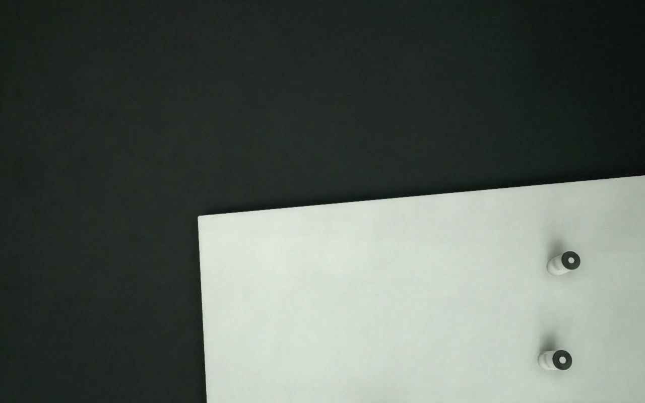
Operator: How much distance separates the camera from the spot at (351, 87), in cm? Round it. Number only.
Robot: 31
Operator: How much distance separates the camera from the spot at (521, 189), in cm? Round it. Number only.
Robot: 29
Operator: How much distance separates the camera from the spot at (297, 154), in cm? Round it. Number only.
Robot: 30
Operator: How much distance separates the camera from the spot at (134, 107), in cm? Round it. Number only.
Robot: 31
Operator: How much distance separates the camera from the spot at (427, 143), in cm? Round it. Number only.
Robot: 31
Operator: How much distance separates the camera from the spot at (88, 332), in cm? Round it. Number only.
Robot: 28
